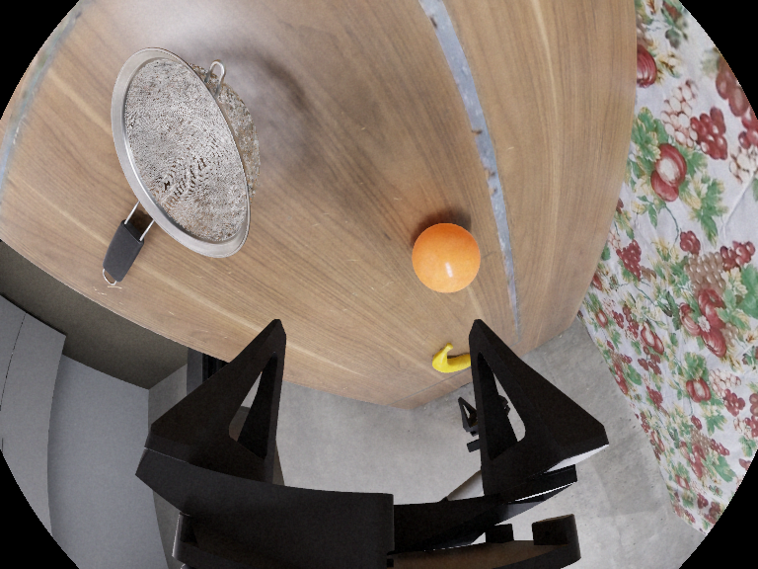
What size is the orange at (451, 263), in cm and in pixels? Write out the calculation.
Real size ≈ 7.2 cm
Endpoints: (421, 233), (470, 282)
Size in pixels = sqrt((470 - 421)^2 + (282 - 233)^2) = 69 px
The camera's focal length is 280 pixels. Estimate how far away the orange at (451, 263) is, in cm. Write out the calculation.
Distance from the camera = focal length * real size / size in pixels = 280 * 7.2 / 69 = 29.2 cm
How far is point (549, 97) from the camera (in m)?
0.21
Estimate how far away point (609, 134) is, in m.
0.26
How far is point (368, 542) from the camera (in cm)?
4.2
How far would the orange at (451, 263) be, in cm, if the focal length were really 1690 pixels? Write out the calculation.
Distance from the camera = focal length * real size / size in pixels = 1690 * 7.2 / 69 = 176.3 cm
